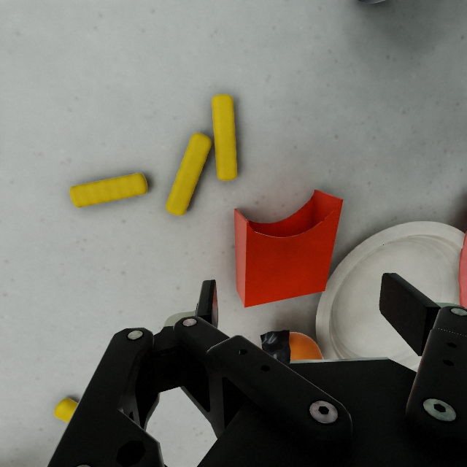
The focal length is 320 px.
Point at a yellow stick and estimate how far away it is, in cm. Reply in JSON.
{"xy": [82, 195], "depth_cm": 19.0}
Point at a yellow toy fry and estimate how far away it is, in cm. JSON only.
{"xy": [228, 161], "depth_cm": 20.4}
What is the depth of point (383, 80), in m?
0.22
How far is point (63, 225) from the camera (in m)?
0.20
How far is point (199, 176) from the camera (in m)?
0.21
